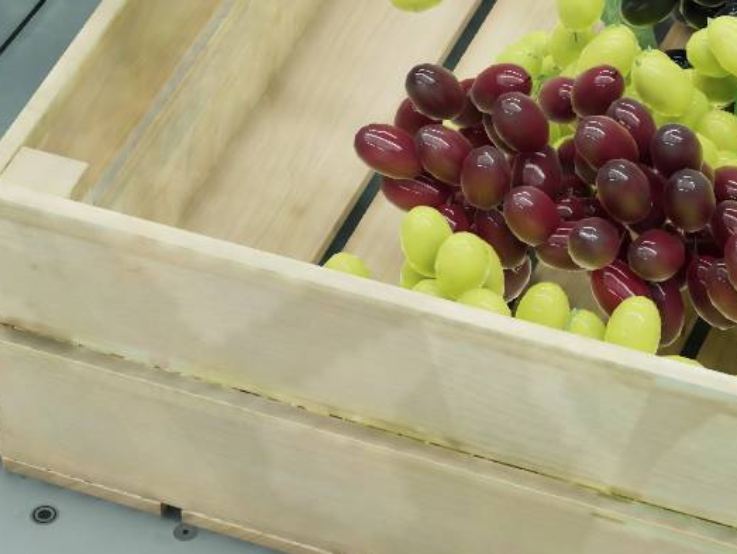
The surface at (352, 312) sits 132cm from the camera.
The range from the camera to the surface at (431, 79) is 141cm.
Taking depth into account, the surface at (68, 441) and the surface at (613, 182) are 22cm apart.
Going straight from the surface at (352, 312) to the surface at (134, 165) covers 19cm.
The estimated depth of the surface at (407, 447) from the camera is 136cm.
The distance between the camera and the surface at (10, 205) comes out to 136cm.
